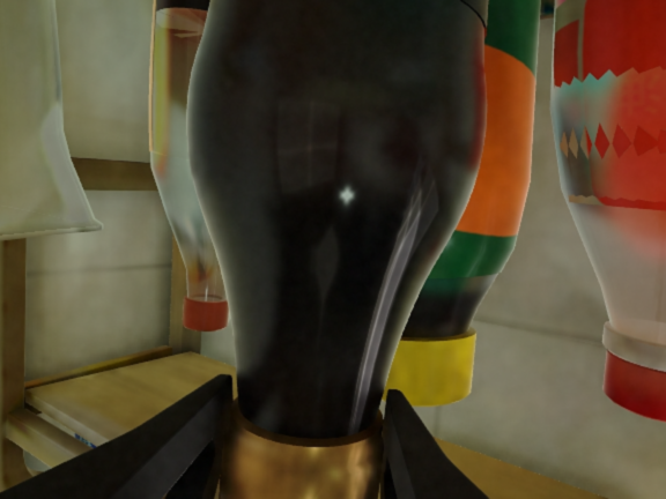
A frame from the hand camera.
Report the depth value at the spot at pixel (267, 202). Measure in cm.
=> About 8.4 centimeters.
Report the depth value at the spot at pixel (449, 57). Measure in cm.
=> About 8.3 centimeters.
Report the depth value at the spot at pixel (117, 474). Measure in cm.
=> About 7.0 centimeters.
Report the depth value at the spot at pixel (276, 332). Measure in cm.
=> About 9.4 centimeters.
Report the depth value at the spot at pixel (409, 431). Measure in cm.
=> About 9.1 centimeters.
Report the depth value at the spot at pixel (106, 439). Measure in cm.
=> About 25.9 centimeters.
